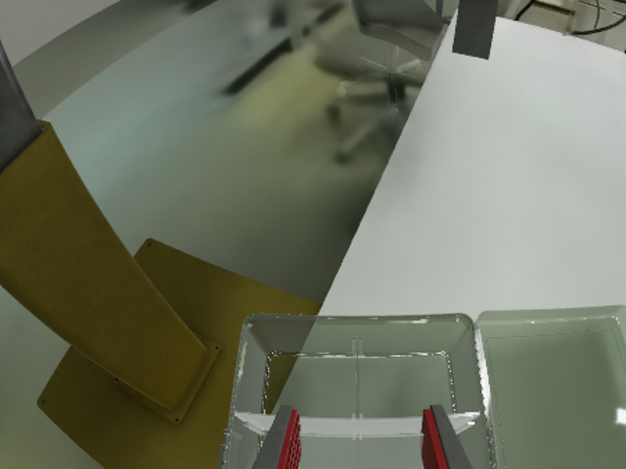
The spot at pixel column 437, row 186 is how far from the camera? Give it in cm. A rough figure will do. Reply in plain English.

I'd say 30 centimetres.

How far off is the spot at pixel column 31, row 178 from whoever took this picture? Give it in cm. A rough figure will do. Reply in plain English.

That's 28 centimetres.

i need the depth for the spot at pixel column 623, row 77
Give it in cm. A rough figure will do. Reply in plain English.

It's about 42 centimetres away.

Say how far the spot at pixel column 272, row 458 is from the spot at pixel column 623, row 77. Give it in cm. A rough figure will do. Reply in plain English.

Just about 68 centimetres.

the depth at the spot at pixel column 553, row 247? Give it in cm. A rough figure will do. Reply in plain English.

The camera is 25 centimetres from the spot at pixel column 553, row 247.

